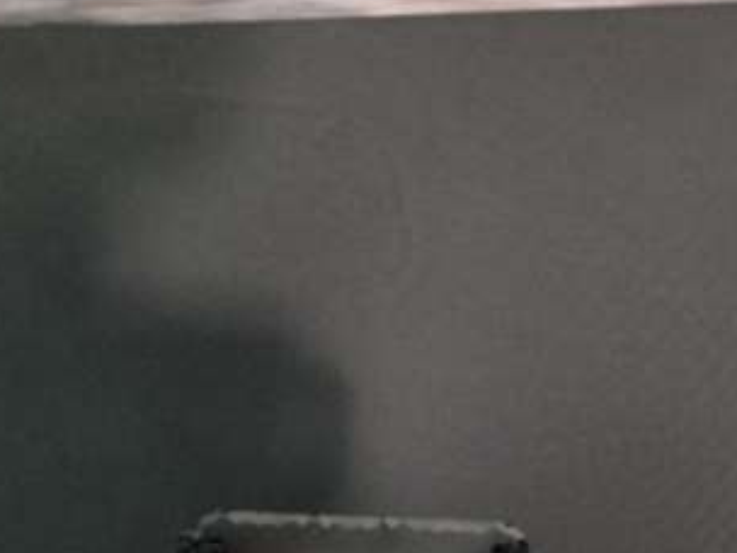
| range to point (122, 122) | 12.2 cm |
| point (486, 447) depth from viewpoint | 13.8 cm |
| distant one of point (110, 73), point (524, 508) | Point (524, 508) |
| lens-to-point (680, 301) distance | 12.7 cm |
